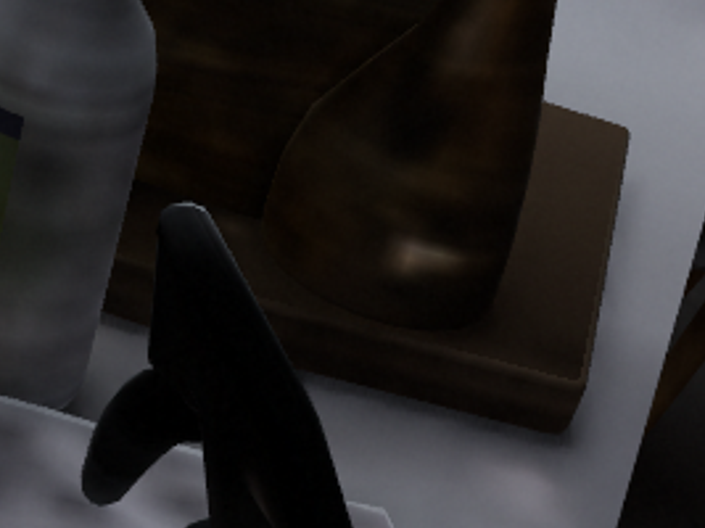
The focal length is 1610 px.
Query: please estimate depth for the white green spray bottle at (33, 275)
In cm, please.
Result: 52.8 centimeters
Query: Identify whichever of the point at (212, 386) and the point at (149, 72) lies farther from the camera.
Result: the point at (149, 72)
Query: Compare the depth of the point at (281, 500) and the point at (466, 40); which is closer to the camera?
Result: the point at (281, 500)
